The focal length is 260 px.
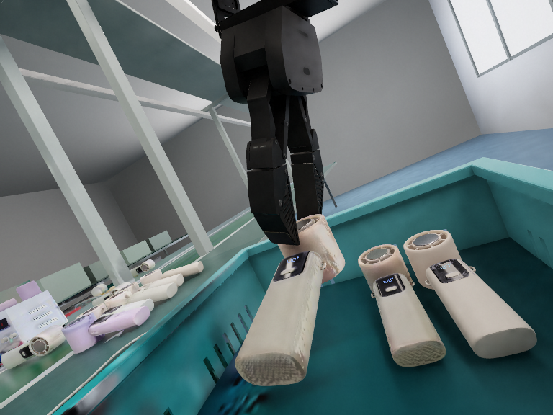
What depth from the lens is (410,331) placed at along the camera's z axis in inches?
9.34

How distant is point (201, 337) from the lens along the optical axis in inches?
14.00

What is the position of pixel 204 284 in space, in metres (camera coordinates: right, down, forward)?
(-0.108, 0.116, 0.391)

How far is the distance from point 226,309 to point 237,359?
27.8 cm

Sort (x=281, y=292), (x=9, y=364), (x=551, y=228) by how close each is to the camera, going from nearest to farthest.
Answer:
(x=281, y=292) < (x=551, y=228) < (x=9, y=364)

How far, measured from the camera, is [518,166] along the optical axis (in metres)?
0.264

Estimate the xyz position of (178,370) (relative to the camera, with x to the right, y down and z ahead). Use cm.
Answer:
(-11.6, 19.4, 31.2)

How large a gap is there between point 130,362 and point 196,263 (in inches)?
18.10

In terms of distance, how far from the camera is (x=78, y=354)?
496mm

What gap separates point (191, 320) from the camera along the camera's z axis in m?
0.352

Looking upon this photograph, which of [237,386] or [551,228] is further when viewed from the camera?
[237,386]

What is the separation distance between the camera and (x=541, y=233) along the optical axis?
263 mm

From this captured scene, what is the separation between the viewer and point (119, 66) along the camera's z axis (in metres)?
0.975

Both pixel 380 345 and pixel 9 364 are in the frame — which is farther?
pixel 9 364

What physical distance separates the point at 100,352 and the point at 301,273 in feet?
1.476

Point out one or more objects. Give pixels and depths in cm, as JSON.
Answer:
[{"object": "cream handheld fan", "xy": [443, 270], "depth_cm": 28.1}, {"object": "lilac fan", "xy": [82, 331], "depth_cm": 50.2}]

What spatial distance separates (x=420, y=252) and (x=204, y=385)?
31.5cm

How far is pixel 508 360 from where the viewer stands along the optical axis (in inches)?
8.16
